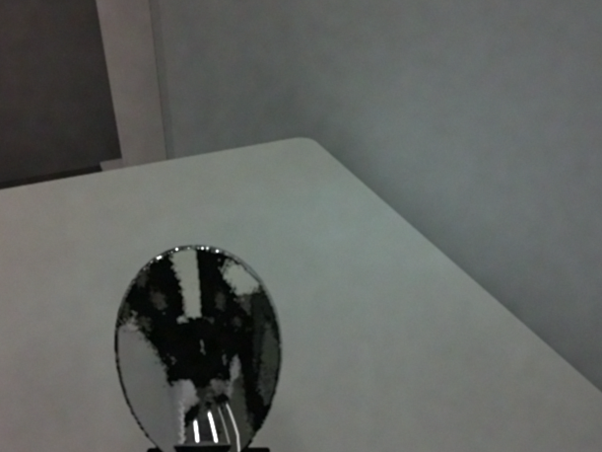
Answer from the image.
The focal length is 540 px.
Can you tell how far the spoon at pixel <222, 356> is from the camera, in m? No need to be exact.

0.09m

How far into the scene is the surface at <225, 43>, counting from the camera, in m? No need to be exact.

1.02m

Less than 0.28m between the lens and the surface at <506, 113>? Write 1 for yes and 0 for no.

0

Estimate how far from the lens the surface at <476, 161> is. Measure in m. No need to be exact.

0.48m

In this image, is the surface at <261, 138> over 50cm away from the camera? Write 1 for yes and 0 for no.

1

